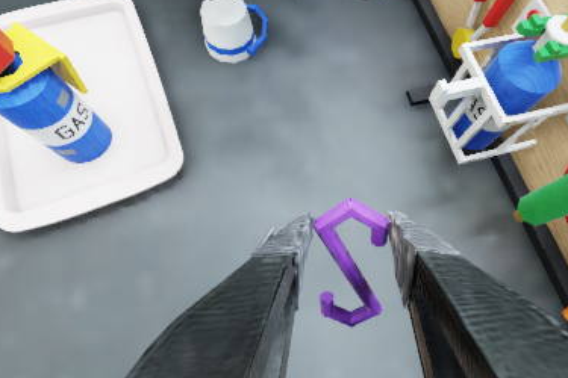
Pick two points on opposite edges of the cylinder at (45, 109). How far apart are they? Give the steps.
Real size ≈ 4.5 cm
Endpoints: (29, 134), (64, 82)
Apparent size = √((64 − 29)² + (134 − 82)²) = 63 px
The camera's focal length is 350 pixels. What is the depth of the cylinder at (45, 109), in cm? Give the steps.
Distance from the camera = focal length × real size / apparent size = 350 × 4.5 / 63 = 25.0 cm
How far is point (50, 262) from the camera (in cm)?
27.2
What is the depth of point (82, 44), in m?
0.351
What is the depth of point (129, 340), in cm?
25.7
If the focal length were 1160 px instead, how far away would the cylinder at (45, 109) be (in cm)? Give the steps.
Distance from the camera = focal length × real size / apparent size = 1160 × 4.5 / 63 = 82.9 cm
